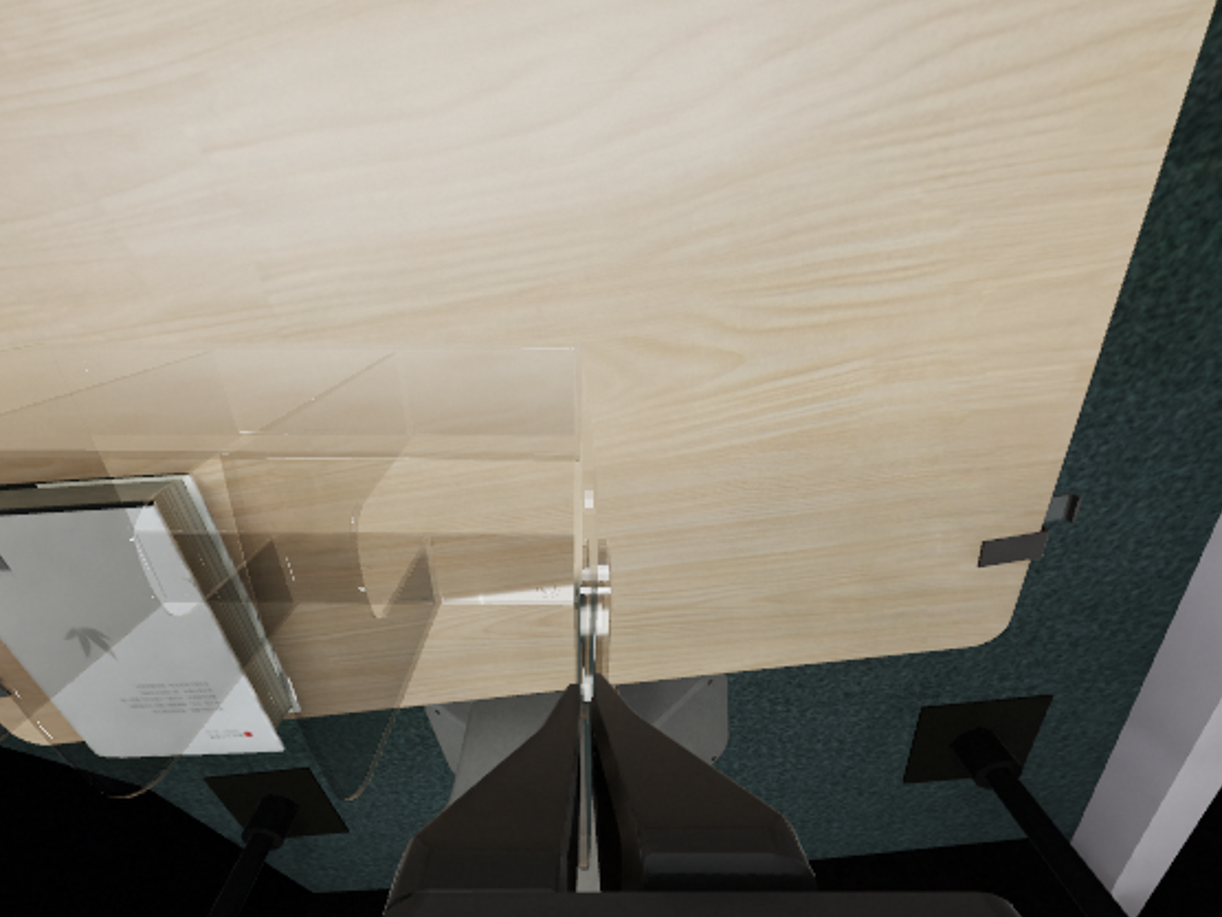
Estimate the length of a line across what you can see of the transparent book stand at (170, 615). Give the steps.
True size ≈ 16.2 cm
Edge pixels: (170, 343), (170, 769)
Size in pixels = 769 - 343 = 426 px
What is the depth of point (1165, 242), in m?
0.818
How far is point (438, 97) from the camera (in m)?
0.227
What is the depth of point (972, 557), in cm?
34.4
